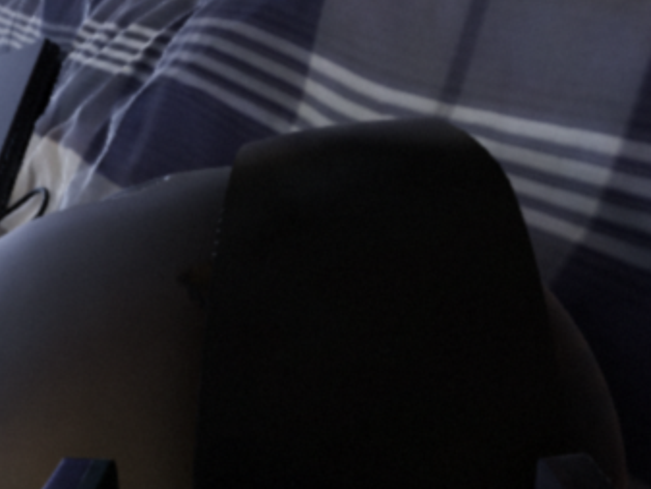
What depth does the camera see the laptop seen at 2,101 at? In cm, please. Roughly is fine. -> 60 centimeters
What is the distance between the camera and the spot at pixel 161,408? In cm, please. Roughly is fine. -> 13 centimeters
From the camera, how far is the spot at pixel 97,49? In cm, please. Roughly is fine. -> 47 centimeters
